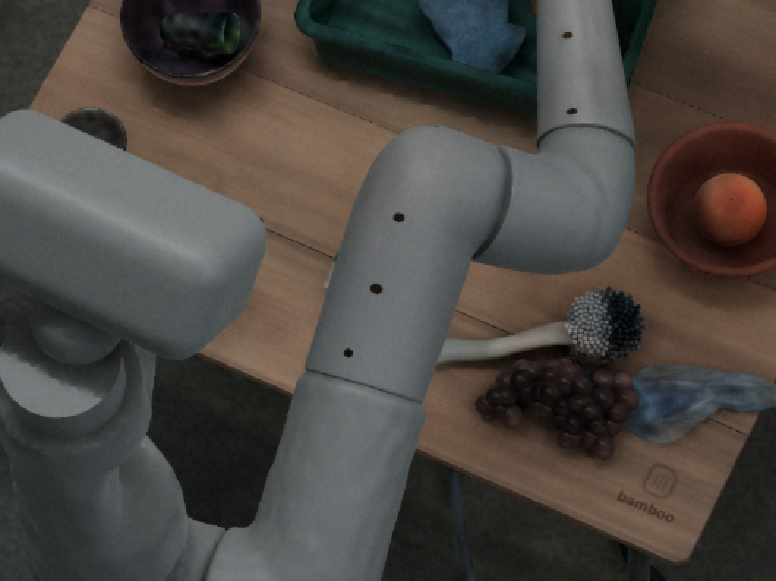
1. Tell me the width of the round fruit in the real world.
Approximately 0.07 meters.
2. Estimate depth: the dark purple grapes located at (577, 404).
Approximately 3.56 meters.
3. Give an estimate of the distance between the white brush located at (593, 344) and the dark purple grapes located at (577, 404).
0.07 meters or so.
